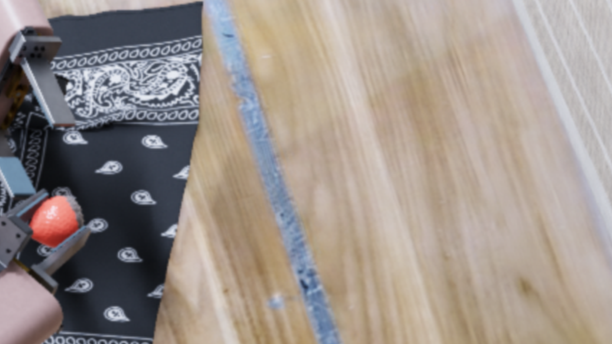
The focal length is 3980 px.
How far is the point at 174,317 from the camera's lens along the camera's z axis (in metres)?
3.428

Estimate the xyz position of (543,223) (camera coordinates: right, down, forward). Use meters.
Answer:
(0.207, 0.045, 3.463)

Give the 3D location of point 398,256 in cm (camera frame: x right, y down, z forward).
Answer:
(8.0, 7.4, 345.2)

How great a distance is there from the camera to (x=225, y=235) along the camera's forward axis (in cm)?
348.4

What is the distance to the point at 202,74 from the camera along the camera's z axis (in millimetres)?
3611

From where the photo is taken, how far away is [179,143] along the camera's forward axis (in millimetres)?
3555

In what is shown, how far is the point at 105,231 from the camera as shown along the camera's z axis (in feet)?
11.465

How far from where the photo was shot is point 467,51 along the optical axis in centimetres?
360.3

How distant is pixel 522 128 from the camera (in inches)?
139.24

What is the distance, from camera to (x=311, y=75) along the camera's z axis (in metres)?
3.599

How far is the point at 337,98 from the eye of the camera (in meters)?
3.578

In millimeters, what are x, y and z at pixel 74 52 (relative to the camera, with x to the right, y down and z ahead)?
(-212, -109, 3636)
